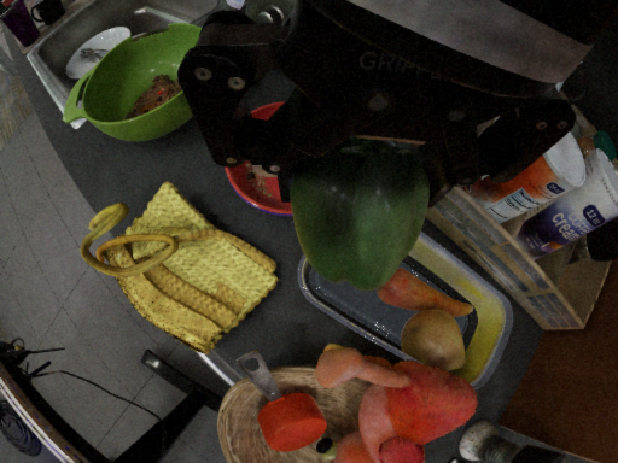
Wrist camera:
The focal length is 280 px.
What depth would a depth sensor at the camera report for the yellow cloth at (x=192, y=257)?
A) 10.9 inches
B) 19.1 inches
A

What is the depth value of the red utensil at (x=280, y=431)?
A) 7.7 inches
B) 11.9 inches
A

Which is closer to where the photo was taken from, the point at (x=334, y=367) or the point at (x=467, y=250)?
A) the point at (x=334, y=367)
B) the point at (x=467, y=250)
A

